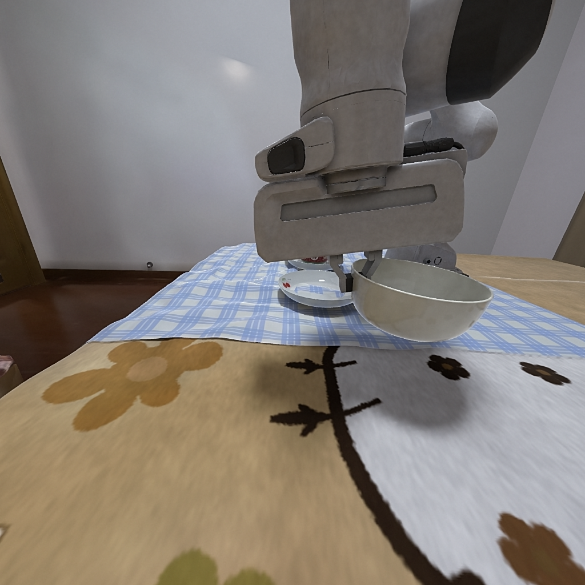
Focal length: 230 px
camera distance difference the plain white bowl at pixel (445, 293) vs the point at (281, 150): 10.1 cm.
the plain white bowl at pixel (445, 293) / the point at (419, 329) distance: 11.3 cm.
the point at (390, 313) depth value: 21.5 cm.
est. distance the point at (390, 313) to the point at (393, 65): 18.9 cm.
